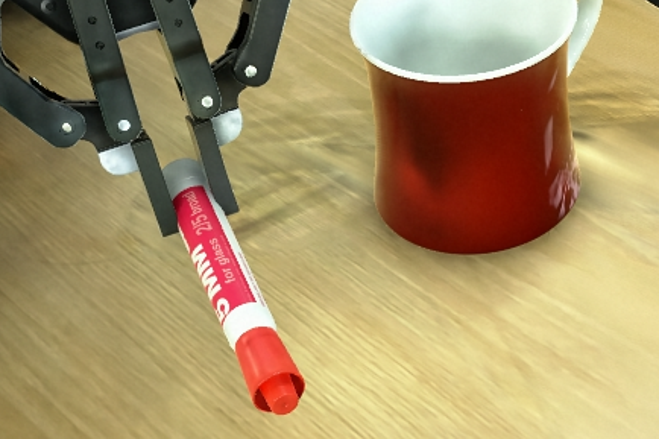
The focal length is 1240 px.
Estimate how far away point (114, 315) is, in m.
0.513
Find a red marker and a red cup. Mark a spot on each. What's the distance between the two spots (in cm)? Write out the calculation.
Red marker: pixel (231, 271), depth ≈ 42.7 cm
Red cup: pixel (500, 23), depth ≈ 54.6 cm
Gap in the image plane ≈ 13.7 cm
Depth gap = 54.6 - 42.7 = 11.9 cm
Distance = sqrt(gap in the image plane^2 + depth gap^2) = sqrt(13.7^2 + 11.9^2) = 18.1 cm
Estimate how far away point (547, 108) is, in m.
0.500
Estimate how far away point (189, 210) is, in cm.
45.1
